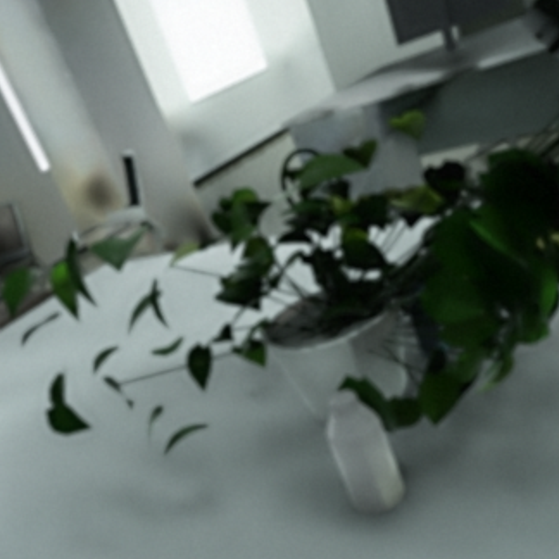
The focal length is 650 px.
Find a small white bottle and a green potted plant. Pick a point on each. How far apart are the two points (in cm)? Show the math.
Small white bottle: pixel (349, 435), depth ≈ 55.0 cm
Green potted plant: pixel (466, 283), depth ≈ 50.2 cm
Difference in the image plane ≈ 15.0 cm
Depth difference = 55.0 − 50.2 = 4.8 cm
Distance = √(difference in the image plane² + depth difference²) = √(15.0² + 4.8²) = 15.7 cm
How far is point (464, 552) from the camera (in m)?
0.51
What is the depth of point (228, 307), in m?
1.22
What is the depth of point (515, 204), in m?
0.52
